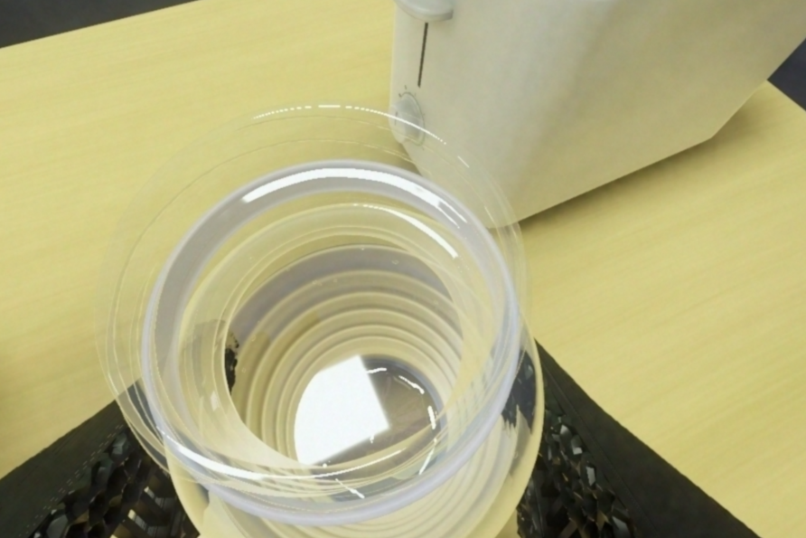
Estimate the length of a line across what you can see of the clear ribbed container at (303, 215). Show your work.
Real size ≈ 3.3 cm
Opposite edges: (159, 465), (519, 228)
Size in the image = √((519 - 159)² + (465 - 228)²) = 431 px
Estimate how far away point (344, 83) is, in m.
0.355
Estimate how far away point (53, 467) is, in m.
0.061
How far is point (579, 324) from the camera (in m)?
0.256
